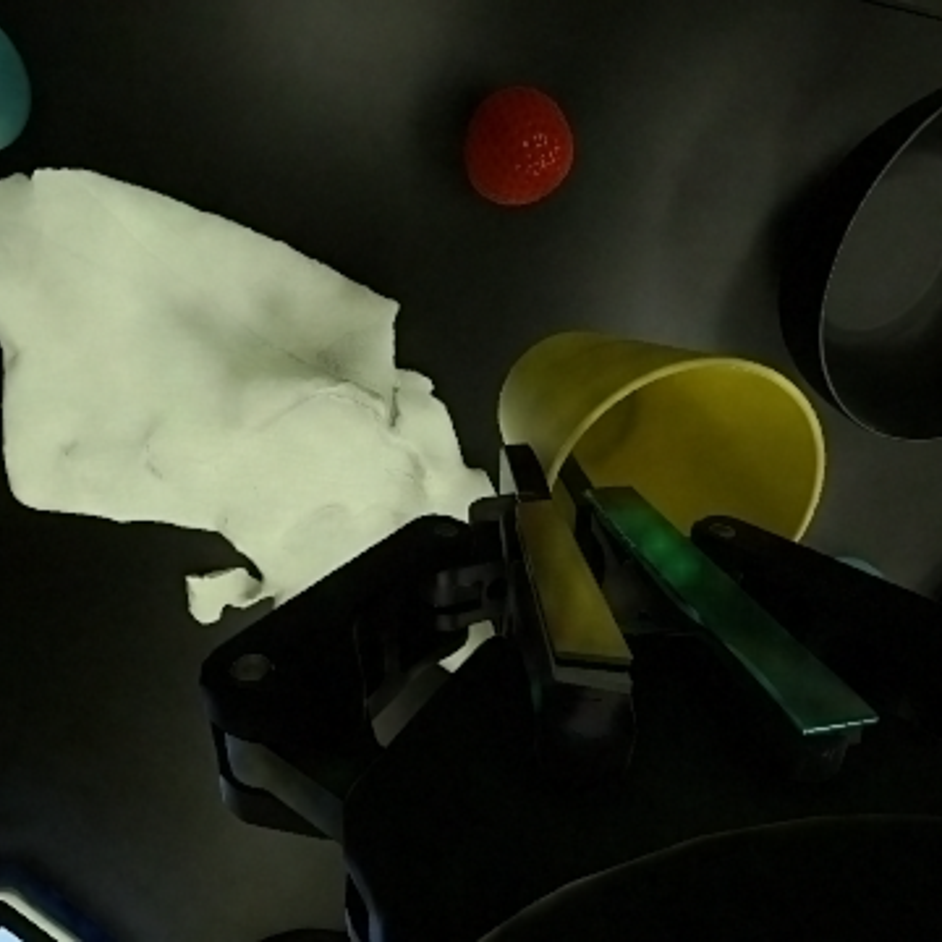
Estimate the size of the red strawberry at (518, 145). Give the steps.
Actual size ≈ 4.6 cm
Opposite edges: (463, 145), (573, 145)
Size in pixels = 573 - 463 = 110 px
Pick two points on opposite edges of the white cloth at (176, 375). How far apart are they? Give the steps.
Actual size ≈ 18.6 cm
Opposite edges: (5, 452), (370, 290)
Size in pixels = sqrt((370 - 5)^2 + (452 - 290)^2) = 399 px
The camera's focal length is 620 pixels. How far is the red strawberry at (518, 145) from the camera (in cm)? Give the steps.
Distance = focal length * actual size / size in pixels = 620 * 4.6 / 110 = 25.9 cm
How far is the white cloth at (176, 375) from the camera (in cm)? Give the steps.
Distance = focal length * actual size / size in pixels = 620 * 18.6 / 399 = 28.9 cm
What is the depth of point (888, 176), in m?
0.323
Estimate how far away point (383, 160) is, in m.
0.289
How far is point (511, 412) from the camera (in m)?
0.202
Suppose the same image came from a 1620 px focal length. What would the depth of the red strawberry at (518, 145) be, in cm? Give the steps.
Distance = focal length * actual size / size in pixels = 1620 * 4.6 / 110 = 67.7 cm
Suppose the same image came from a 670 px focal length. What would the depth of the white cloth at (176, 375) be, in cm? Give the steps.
Distance = focal length * actual size / size in pixels = 670 * 18.6 / 399 = 31.2 cm
